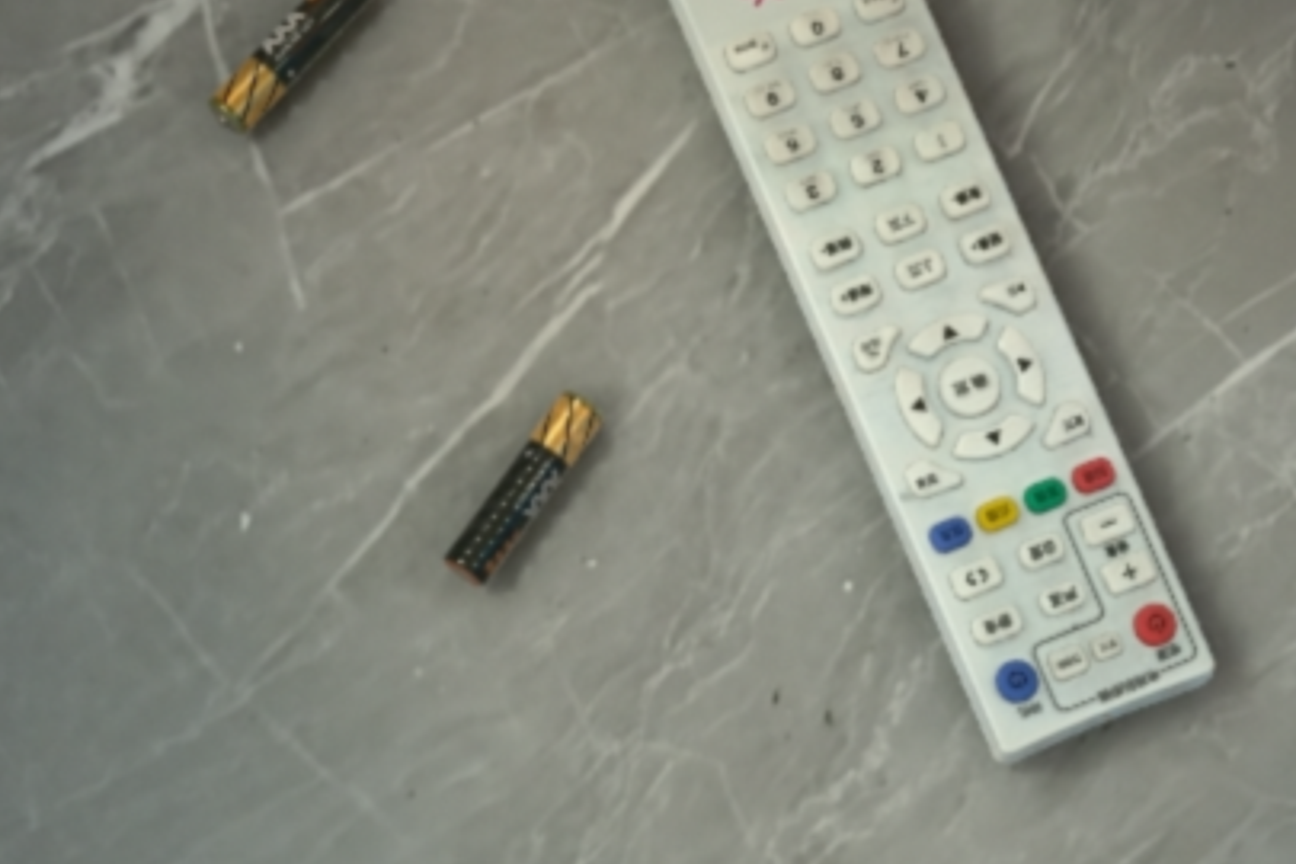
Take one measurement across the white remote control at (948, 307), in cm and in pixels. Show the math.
Physical span ≈ 4.9 cm
Edge pixels: (822, 361), (1042, 267)
Span in the image = √((1042 - 822)² + (361 - 267)²) = 239 px
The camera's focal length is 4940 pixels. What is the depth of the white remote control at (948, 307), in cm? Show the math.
Distance = focal length · physical span / span in the image = 4940 · 4.9 / 239 = 101.3 cm
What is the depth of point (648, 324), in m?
1.016
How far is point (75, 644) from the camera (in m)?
0.989
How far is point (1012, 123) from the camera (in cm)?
103.4
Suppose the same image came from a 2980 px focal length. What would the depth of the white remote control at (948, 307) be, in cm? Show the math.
Distance = focal length · physical span / span in the image = 2980 · 4.9 / 239 = 61.1 cm
